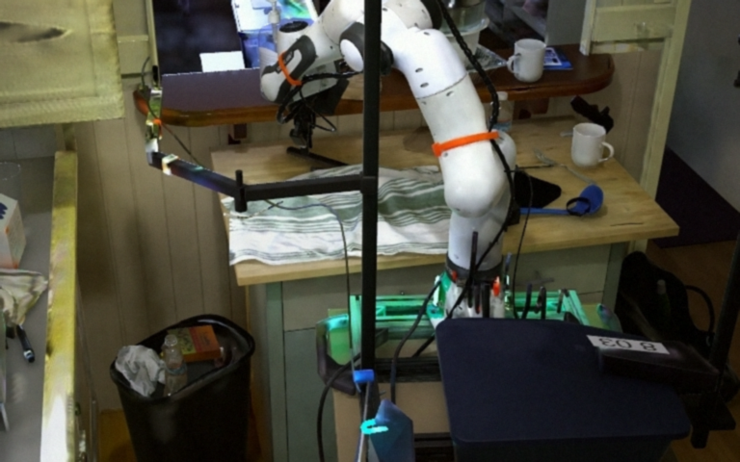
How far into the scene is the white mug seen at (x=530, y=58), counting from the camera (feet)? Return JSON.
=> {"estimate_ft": 9.0}
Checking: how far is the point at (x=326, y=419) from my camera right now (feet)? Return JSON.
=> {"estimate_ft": 8.4}
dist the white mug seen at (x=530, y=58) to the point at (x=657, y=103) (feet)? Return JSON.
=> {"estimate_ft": 1.9}
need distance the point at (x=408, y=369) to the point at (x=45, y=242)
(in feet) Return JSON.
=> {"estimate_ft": 3.1}
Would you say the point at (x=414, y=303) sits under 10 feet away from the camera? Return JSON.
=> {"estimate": true}
